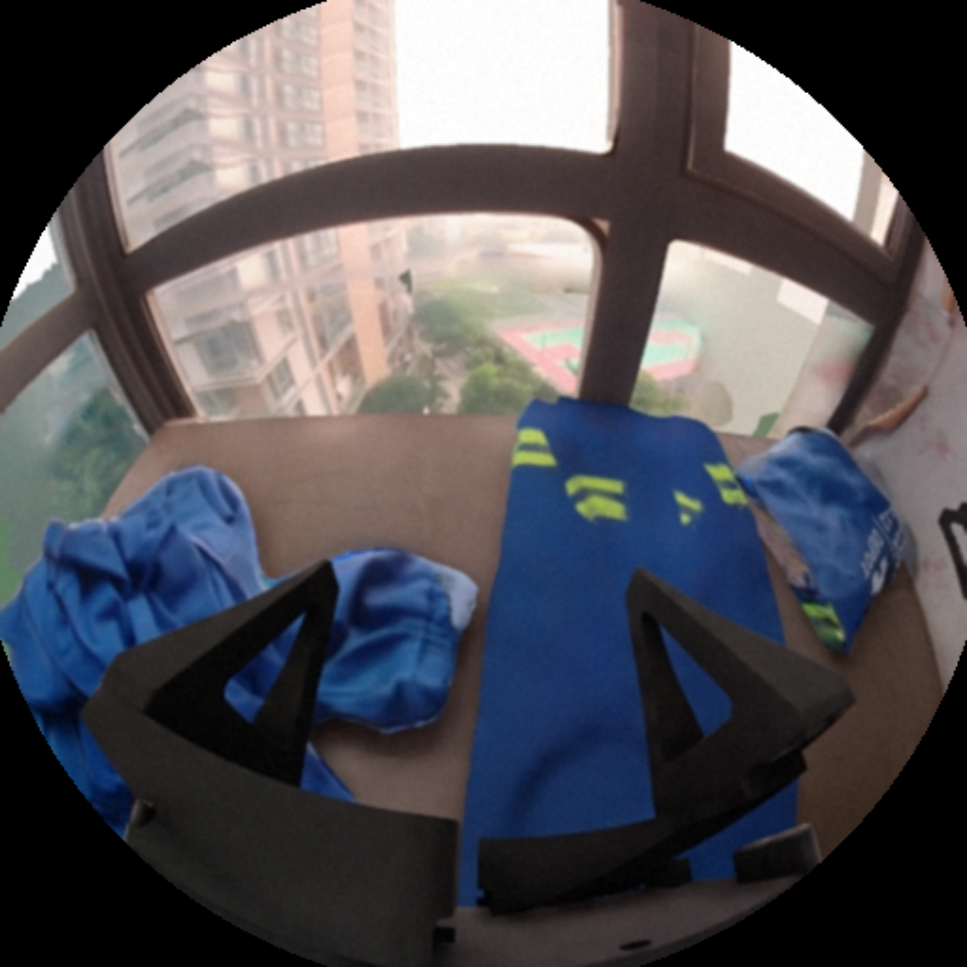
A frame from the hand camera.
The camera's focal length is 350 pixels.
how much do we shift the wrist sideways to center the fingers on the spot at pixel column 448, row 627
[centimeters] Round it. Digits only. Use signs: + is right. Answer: -3
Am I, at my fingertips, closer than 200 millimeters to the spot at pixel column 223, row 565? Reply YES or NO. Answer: NO
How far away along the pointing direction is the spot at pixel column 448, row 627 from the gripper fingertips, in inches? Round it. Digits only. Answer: 3
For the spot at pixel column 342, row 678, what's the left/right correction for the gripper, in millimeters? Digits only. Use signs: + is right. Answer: -101
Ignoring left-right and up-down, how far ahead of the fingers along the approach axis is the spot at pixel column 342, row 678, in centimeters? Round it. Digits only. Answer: 3
